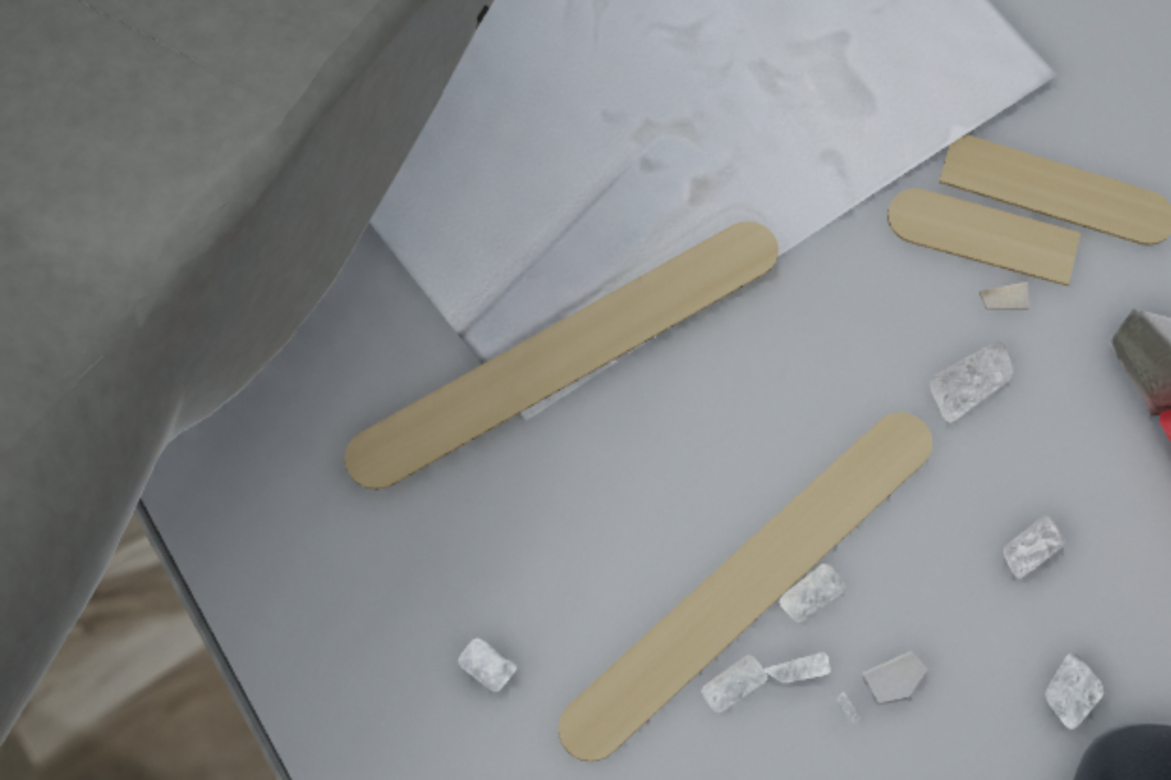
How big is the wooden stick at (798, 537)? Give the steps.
True size ~ 15.1 cm
Endpoints: (566, 751), (924, 423)
Size in the image = sqrt((924 - 566)**2 + (751 - 423)**2) = 486 px
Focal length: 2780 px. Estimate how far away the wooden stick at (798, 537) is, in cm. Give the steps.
Distance from the camera = focal length * true size / size in the image = 2780 * 15.1 / 486 = 86.4 cm
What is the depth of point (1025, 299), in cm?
88.0
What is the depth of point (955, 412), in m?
0.861
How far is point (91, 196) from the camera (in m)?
0.644
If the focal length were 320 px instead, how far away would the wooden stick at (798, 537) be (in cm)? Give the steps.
Distance from the camera = focal length * true size / size in the image = 320 * 15.1 / 486 = 9.9 cm
